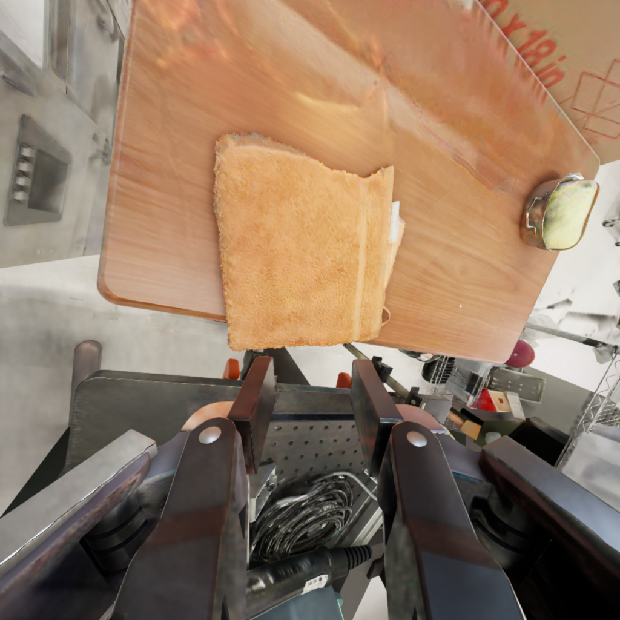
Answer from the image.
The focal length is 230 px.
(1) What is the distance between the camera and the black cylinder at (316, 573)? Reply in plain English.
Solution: The depth at the black cylinder at (316, 573) is 33.2 cm.
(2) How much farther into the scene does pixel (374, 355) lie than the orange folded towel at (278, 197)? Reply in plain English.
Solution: Relative to the camera, pixel (374, 355) is deeper than the orange folded towel at (278, 197) by 112.4 cm.
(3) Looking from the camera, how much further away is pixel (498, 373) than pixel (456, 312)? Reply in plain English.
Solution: The range offset of pixel (498, 373) beyond pixel (456, 312) is 94.7 cm.
